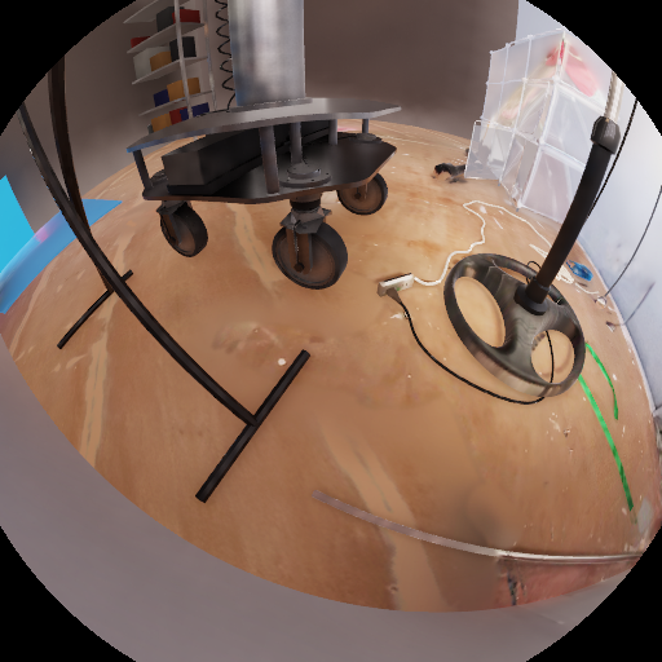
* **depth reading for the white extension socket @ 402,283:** 56.9 cm.
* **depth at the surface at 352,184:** 38.4 cm.
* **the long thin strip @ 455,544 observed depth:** 26.7 cm.
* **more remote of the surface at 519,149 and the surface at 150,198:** The surface at 519,149.
